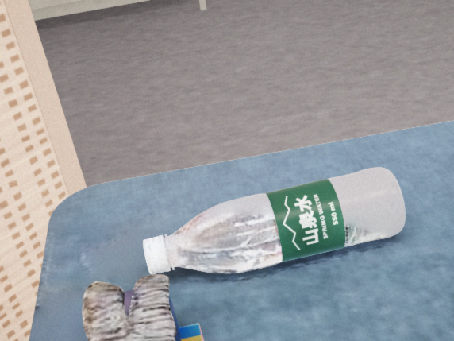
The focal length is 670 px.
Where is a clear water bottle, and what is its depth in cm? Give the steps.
Pixel: (279, 215)
Opposite edges: (166, 253), (402, 196)
Apparent size = √((402 - 166)² + (253 - 196)²) = 243 px
Real size ≈ 21.0 cm
Distance from the camera = focal length × real size / apparent size = 670 × 21.0 / 243 = 57.9 cm
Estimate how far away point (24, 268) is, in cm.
102.8
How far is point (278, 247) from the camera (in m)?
0.571
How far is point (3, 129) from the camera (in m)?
0.929
